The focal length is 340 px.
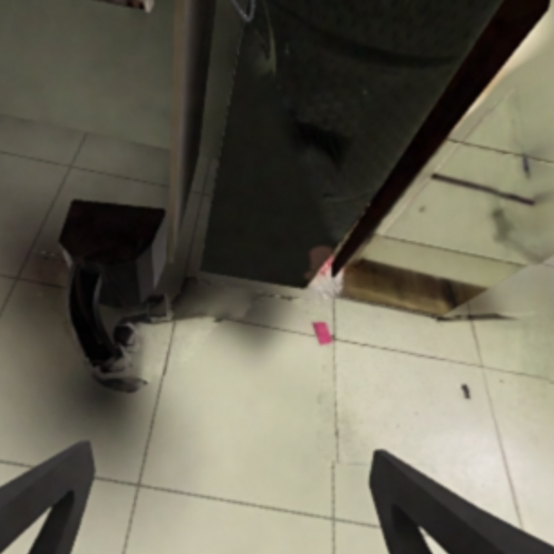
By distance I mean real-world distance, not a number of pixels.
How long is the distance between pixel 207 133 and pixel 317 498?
1160 millimetres

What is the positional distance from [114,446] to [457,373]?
979 mm

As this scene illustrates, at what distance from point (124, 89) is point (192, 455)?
1.117 m

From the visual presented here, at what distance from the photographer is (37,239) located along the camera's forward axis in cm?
89.8

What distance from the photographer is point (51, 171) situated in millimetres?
1049

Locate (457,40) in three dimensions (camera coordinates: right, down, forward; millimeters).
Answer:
(214, -303, 579)

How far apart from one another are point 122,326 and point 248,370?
357mm

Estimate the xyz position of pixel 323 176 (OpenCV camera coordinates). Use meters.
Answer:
(0.060, -0.182, 0.752)

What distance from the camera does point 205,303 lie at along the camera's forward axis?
967 millimetres

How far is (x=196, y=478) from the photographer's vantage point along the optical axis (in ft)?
2.327

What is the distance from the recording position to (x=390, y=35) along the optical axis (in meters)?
0.563

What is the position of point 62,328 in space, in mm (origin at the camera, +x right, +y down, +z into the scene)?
(-593, 148, 785)

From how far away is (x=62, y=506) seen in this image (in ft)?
0.253

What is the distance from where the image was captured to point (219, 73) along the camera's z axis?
1074 mm

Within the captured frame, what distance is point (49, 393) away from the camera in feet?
2.267

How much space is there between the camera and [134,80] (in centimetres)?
106.8
